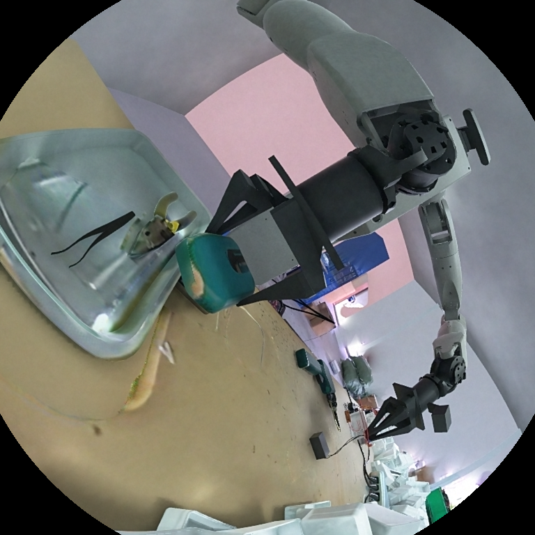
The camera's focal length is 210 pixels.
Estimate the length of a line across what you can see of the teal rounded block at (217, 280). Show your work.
Physical size ≈ 6.7 cm
Edge pixels: (196, 234), (230, 307)
Apparent size = √((230 − 196)² + (307 − 234)²) = 81 px
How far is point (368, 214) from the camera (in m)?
0.15
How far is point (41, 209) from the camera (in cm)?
9.3
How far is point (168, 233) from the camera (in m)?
0.23
